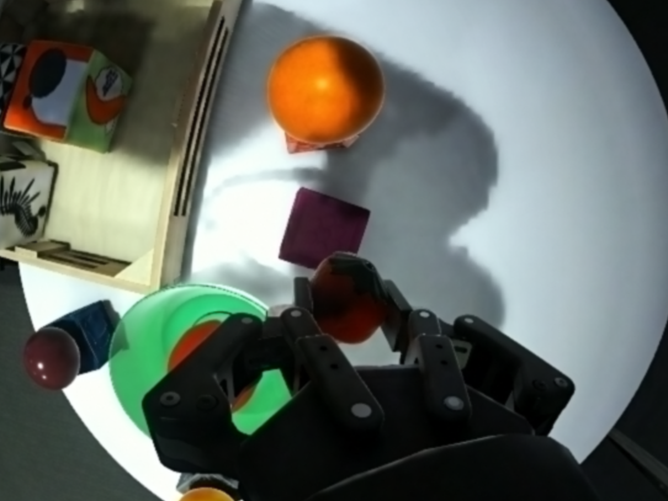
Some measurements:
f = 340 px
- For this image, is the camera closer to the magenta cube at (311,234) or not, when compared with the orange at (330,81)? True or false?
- False.
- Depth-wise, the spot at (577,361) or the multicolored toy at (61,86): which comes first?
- The multicolored toy at (61,86).
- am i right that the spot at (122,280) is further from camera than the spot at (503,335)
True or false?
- True.
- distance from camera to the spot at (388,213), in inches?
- 11.8 inches.
